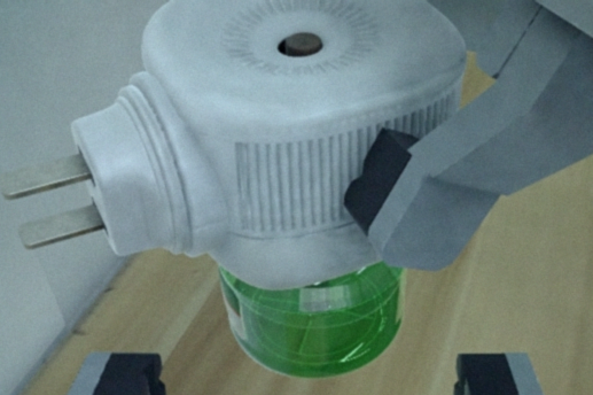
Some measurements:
**Question:** Estimate the straight-line distance from the gripper tips to the spot at (176,286). Answer in centimetres. Digits only.
**Answer:** 28.8

**Question:** So is the spot at (592,343) left of the fingers, or right of them?
**Answer:** right

**Question:** Tell me how far the end effector's fingertips are from the spot at (104,72). Answer in centimetres. Digits only.
**Answer:** 29.3

